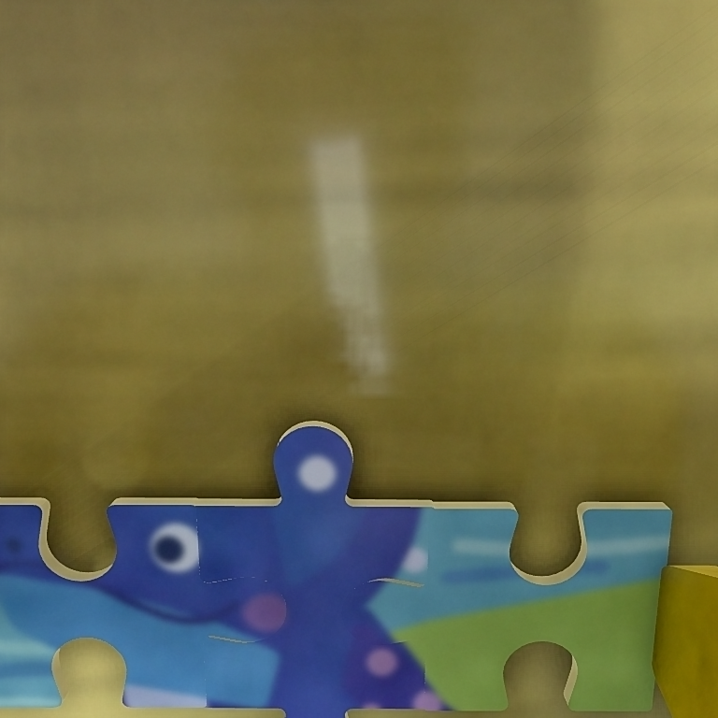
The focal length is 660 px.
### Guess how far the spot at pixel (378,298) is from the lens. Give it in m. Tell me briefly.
The distance between the lens and the spot at pixel (378,298) is 0.088 m.

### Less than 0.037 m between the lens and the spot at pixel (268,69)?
nope

